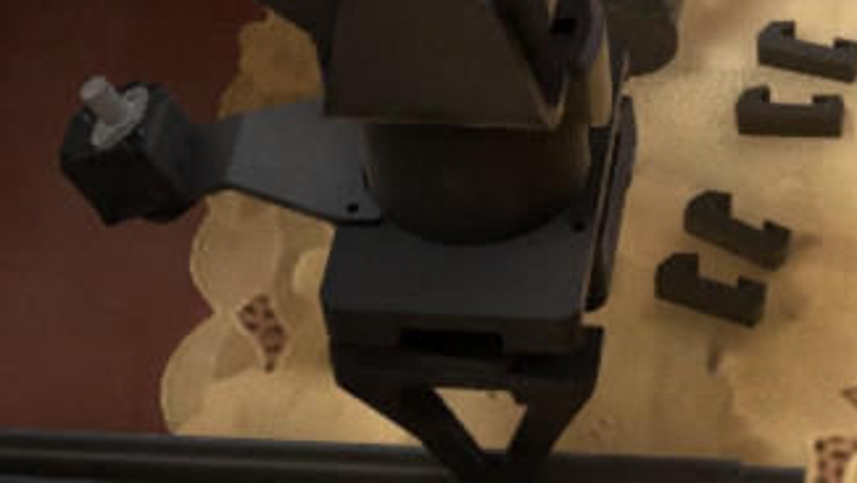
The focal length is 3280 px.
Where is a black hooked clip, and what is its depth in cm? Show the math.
Position in the image: (784, 122)
Edge pixels: (733, 110), (846, 113)
Apparent span = √((846 - 733)² + (113 - 110)²) = 113 px
Real span ≈ 3.4 cm
Distance from the camera = focal length × real span / apparent span = 3280 × 3.4 / 113 = 98.7 cm
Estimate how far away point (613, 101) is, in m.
0.85
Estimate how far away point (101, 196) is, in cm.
83.8
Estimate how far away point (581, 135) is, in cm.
82.3
